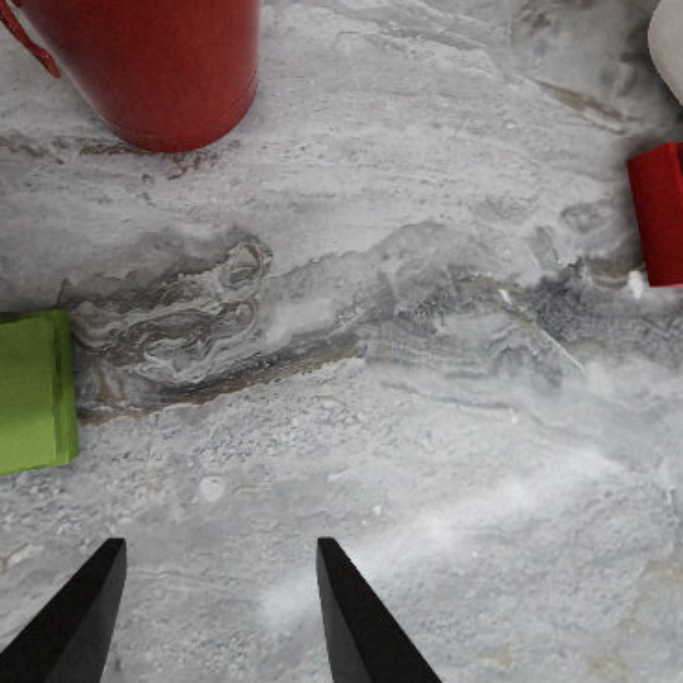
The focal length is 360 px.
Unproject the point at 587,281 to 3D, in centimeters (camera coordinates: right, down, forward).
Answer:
(10.6, -3.7, 20.4)

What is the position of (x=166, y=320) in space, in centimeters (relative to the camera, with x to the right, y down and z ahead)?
(-8.4, -1.2, 15.1)

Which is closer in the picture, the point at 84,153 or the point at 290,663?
the point at 84,153

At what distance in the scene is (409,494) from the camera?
7.28 inches

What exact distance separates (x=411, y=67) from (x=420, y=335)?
14.1 centimetres

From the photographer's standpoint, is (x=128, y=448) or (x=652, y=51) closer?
(x=128, y=448)

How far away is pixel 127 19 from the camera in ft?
0.224

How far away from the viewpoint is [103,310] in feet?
0.469

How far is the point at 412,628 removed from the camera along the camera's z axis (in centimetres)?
18.7

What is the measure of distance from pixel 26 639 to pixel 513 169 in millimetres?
235

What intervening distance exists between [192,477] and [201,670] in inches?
2.71

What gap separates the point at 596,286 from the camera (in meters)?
0.205

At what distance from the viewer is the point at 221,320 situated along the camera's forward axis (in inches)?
6.24

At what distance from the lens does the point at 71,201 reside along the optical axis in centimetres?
13.4

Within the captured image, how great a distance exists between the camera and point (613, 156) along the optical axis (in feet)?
0.676

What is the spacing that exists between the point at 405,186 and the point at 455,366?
88mm

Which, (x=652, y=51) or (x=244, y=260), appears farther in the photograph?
(x=652, y=51)
